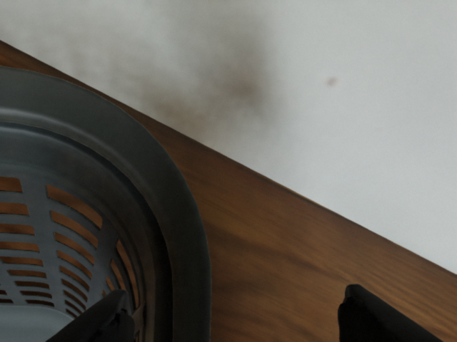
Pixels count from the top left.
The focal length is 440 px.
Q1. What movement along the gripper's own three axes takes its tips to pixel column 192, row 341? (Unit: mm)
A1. left by 12, down by 23 and forward by 16

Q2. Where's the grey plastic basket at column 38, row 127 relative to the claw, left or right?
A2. left

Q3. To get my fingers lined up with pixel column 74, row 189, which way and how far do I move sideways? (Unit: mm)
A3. left by 61

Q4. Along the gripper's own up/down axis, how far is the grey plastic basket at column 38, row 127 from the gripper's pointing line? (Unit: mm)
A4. up by 24

